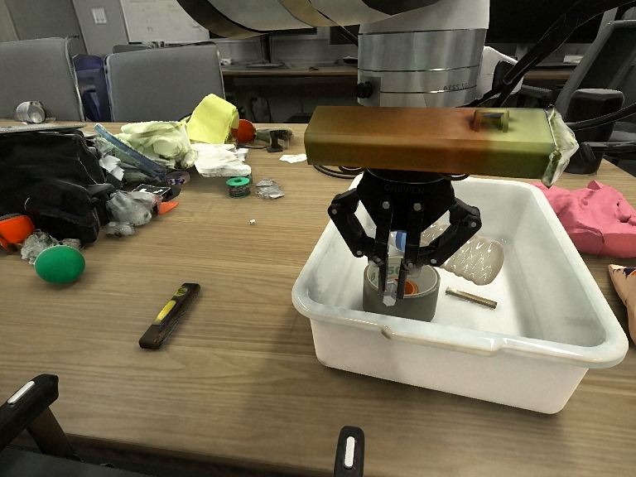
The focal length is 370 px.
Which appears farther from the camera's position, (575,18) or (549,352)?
(549,352)

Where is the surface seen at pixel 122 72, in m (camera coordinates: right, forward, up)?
(-0.782, 1.476, 0.666)

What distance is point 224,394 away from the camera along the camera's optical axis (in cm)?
35.5

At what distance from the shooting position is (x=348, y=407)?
0.34 m

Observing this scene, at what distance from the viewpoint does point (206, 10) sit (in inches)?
8.92

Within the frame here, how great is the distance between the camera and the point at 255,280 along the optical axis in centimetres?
51.6

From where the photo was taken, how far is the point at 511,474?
0.28m

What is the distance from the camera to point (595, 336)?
11.61 inches

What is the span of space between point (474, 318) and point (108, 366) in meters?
0.41

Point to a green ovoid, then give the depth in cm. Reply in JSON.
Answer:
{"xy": [65, 270], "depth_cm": 49.9}

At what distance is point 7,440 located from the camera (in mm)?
232

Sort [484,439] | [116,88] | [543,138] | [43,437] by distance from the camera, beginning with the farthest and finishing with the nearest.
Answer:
[116,88] > [484,439] > [43,437] > [543,138]

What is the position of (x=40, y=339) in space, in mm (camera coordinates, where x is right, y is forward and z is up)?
(-321, 427, -117)

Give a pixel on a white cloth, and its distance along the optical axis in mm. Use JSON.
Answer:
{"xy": [220, 156], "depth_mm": 844}

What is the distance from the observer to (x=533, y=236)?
1.572 ft

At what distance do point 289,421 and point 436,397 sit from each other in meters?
0.14

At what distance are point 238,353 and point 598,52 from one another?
69.67 inches

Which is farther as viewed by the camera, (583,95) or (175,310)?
(583,95)

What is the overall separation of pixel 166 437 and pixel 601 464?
35.5 centimetres
